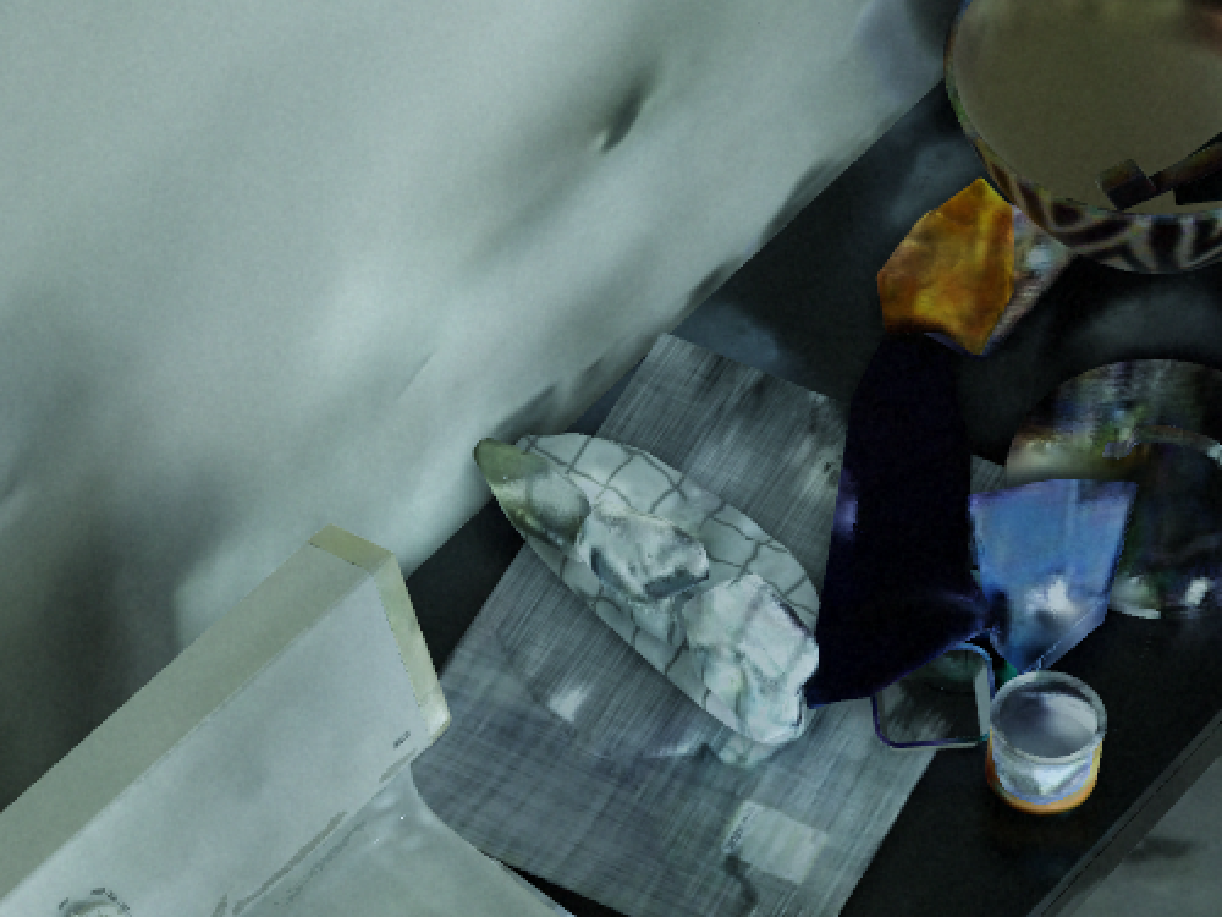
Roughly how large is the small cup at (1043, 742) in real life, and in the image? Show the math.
Actual size: about 9.7 cm
Opposite edges: (1032, 814), (1055, 672)
Size in the image = sqrt((1055 - 1032)^2 + (814 - 672)^2) = 144 px
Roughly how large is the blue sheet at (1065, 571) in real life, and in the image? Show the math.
Actual size: about 9.4 cm
Opposite edges: (983, 587), (1118, 562)
Size in the image = sqrt((1118 - 983)^2 + (587 - 562)^2) = 137 px
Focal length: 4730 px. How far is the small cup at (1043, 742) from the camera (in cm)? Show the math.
Distance from the camera = focal length * actual size / size in the image = 4730 * 9.7 / 144 = 318.6 cm
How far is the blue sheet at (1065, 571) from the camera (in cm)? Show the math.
Distance from the camera = focal length * actual size / size in the image = 4730 * 9.4 / 137 = 324.5 cm
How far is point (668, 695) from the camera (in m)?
3.284
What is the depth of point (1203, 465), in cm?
331.1
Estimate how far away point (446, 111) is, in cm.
305.0
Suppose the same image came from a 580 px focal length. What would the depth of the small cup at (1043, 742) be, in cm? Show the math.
Distance from the camera = focal length * actual size / size in the image = 580 * 9.7 / 144 = 39.1 cm
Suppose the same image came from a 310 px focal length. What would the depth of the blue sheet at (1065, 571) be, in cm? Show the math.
Distance from the camera = focal length * actual size / size in the image = 310 * 9.4 / 137 = 21.3 cm
